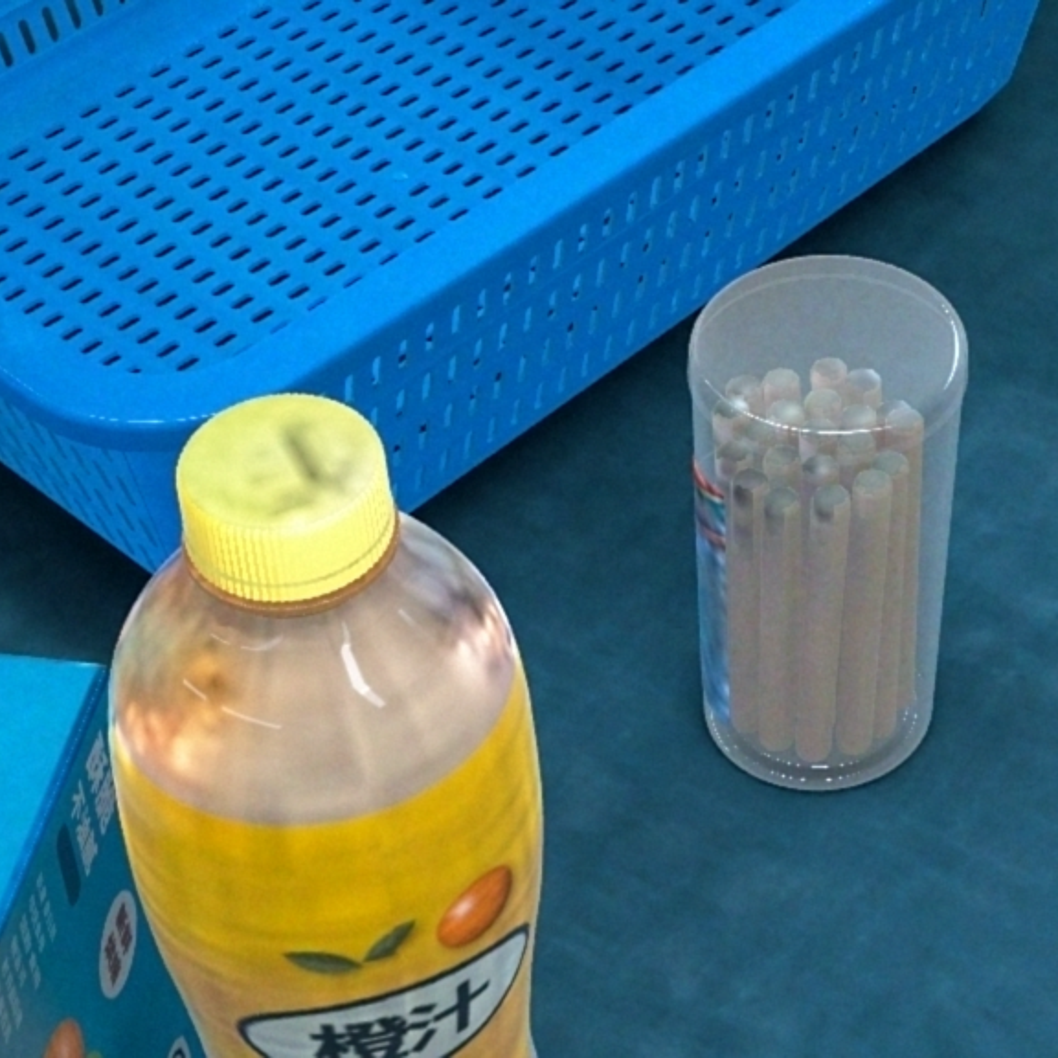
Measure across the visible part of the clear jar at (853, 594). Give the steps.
Physical span ≈ 5.1 cm
Edge pixels: (698, 593), (941, 595)
Span in pixels = √((941 − 698)² + (595 − 593)²) = 243 px
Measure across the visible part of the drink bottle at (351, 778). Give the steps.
Physical span ≈ 6.5 cm
Edge pixels: (113, 778), (539, 778)
Span in pixels = 539 − 113 = 426 px
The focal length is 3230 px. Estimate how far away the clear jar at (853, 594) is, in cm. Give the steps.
Distance from the camera = focal length × physical span / span in pixels = 3230 × 5.1 / 243 = 67.8 cm
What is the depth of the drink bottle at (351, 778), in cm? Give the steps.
Distance from the camera = focal length × physical span / span in pixels = 3230 × 6.5 / 426 = 49.3 cm
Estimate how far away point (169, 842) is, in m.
0.483
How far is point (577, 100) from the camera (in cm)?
87.6
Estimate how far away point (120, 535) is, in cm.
73.0
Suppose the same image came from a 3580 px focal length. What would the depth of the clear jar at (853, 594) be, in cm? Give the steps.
Distance from the camera = focal length × physical span / span in pixels = 3580 × 5.1 / 243 = 75.1 cm
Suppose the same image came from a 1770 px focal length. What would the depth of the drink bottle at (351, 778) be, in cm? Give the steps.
Distance from the camera = focal length × physical span / span in pixels = 1770 × 6.5 / 426 = 27.0 cm
